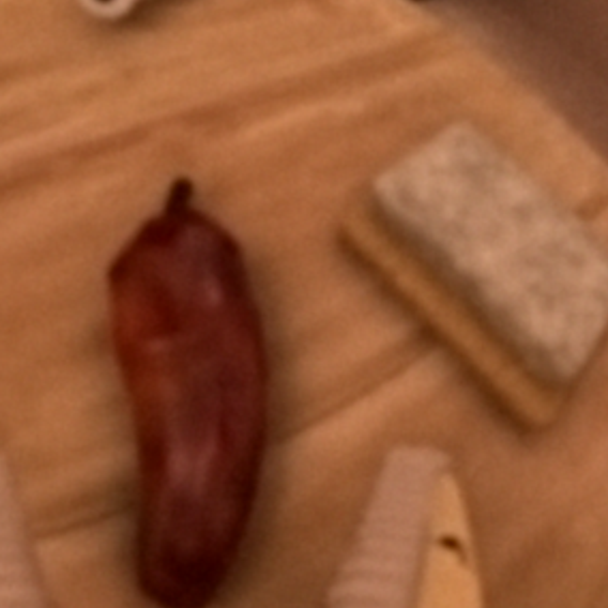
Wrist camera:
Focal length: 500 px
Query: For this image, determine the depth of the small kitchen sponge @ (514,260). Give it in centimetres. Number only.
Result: 17.4
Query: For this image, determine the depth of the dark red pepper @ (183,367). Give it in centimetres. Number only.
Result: 13.7
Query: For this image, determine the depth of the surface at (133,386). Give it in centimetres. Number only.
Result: 14.2
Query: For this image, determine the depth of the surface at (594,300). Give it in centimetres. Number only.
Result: 17.0
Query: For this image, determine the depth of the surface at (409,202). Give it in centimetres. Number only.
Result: 17.9
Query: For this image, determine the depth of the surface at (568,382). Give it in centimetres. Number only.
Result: 17.1
